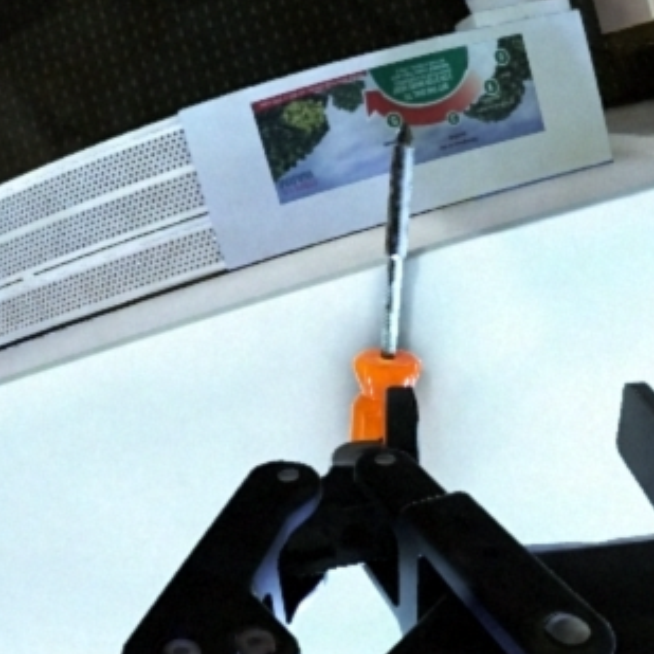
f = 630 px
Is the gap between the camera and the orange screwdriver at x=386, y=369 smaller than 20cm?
no
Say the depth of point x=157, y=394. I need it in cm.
30.0cm
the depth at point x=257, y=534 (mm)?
99mm
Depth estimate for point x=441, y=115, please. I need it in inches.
16.5in
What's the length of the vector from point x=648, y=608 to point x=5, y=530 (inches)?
13.8in
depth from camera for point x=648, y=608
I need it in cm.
7.5cm
